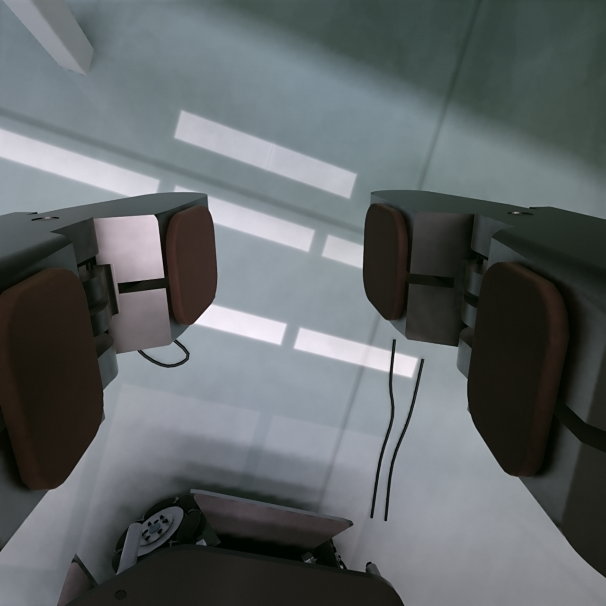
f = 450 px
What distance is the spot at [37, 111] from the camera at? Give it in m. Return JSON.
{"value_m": 0.66}
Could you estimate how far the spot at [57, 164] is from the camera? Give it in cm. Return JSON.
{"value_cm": 67}
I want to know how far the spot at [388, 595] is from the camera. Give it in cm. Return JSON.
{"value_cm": 60}
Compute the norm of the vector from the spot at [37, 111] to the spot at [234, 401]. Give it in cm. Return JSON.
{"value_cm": 54}
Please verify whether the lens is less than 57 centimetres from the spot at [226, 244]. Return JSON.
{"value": false}
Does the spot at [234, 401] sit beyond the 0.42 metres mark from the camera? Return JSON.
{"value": true}
